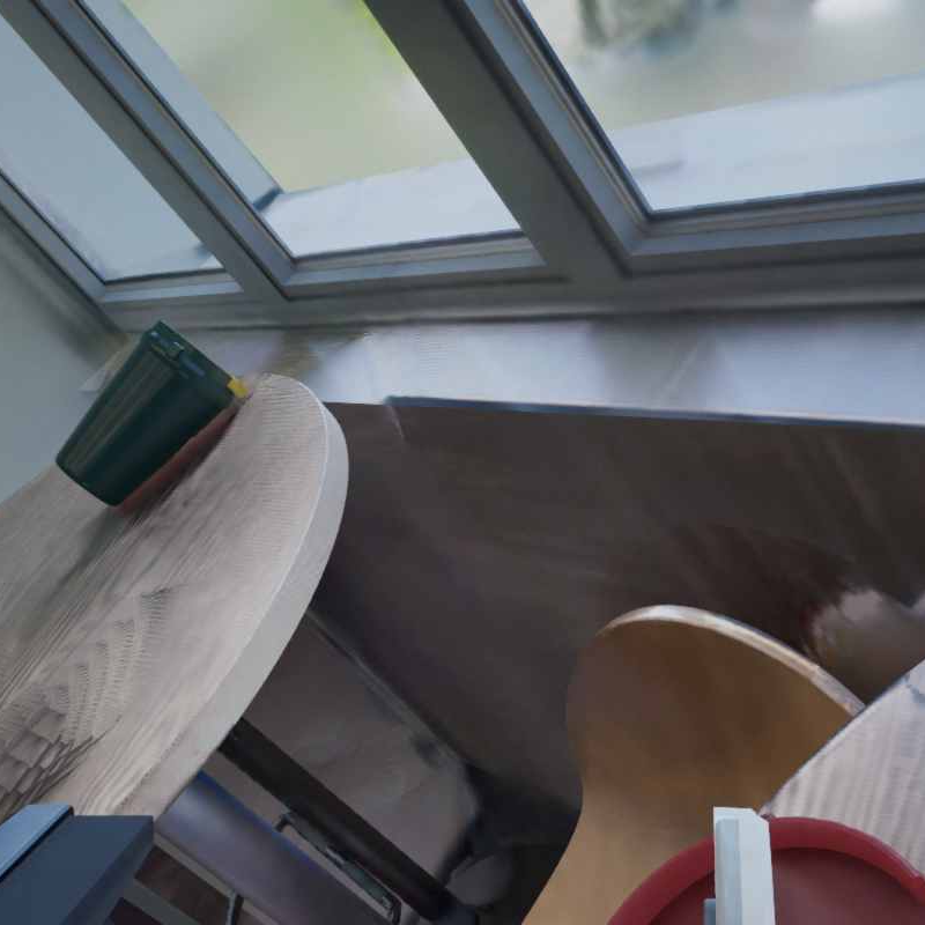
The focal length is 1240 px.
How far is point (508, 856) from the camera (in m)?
1.974
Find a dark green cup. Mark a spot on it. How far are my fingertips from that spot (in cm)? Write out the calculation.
Where the fingertips would meet: at (609, 837), depth ≈ 12.9 cm
Dark green cup: at (156, 401), depth ≈ 96.0 cm
Ahead = object depth - fingertip depth = 96.0 - 12.9 = 83.1 cm
Right of the fingertips ≈ -34.6 cm
Down from the fingertips ≈ -8.6 cm
Straight-line distance = √(ahead² + right² + down²) = √(83.1² + (-34.6)² + (-8.6)²) = 90.4 cm
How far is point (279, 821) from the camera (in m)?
1.778
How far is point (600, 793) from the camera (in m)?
0.886
